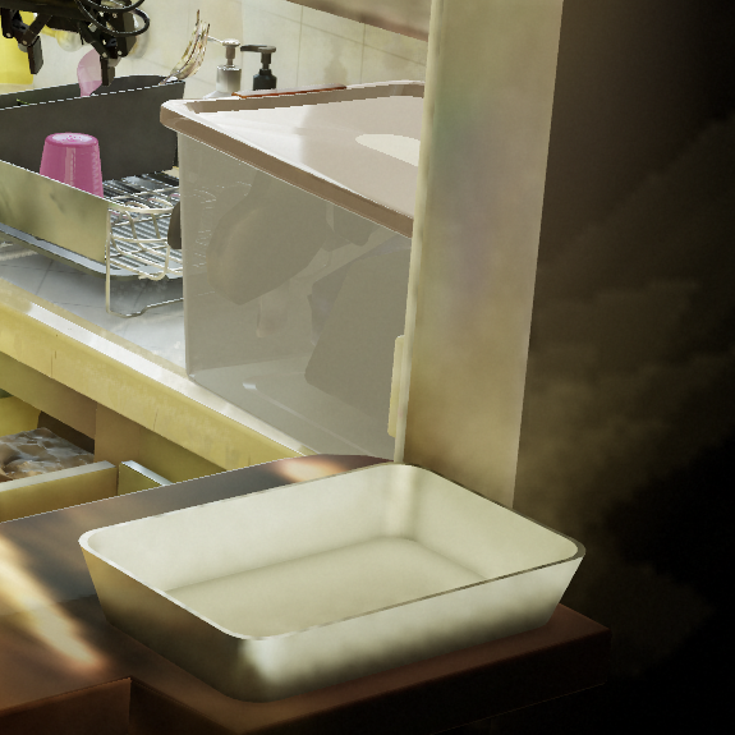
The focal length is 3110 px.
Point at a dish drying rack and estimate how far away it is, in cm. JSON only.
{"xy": [74, 230], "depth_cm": 319.5}
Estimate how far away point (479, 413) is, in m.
2.178
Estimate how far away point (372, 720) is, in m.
1.986
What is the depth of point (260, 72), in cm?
359.2
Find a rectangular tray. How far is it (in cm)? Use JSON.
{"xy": [253, 596], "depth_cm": 211.0}
